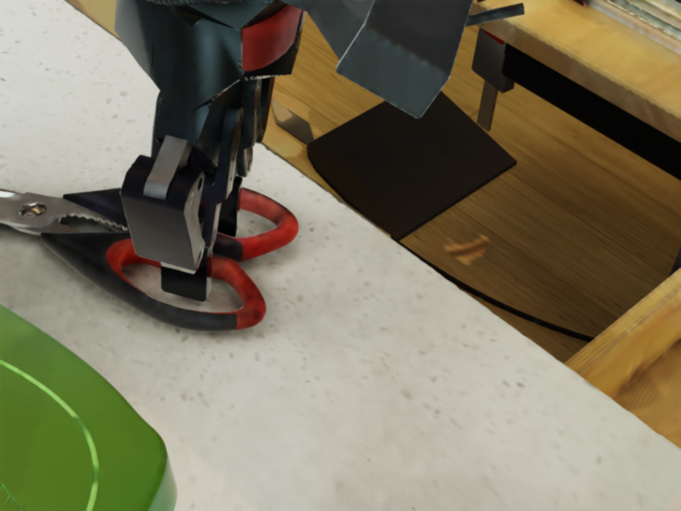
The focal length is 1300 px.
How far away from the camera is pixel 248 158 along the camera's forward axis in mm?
594

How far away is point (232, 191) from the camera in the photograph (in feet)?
1.978

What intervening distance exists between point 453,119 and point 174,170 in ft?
5.744

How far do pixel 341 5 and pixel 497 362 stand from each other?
0.689ft

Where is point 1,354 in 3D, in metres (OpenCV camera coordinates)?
(-0.074, 0.021, 0.283)

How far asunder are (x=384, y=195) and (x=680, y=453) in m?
1.507

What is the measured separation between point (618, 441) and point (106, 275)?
24.0cm

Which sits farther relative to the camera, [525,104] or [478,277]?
[525,104]

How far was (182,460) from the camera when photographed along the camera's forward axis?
0.538m

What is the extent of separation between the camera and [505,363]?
595 millimetres

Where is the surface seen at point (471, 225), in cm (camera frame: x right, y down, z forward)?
(20.6, -4.7, 204.6)

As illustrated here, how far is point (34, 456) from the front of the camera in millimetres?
261

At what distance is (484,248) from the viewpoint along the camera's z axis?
2.011 metres

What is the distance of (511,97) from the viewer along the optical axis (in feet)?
7.561

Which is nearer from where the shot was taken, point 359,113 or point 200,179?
point 200,179

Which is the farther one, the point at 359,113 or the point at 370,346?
the point at 359,113

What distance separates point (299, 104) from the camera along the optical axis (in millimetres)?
2227
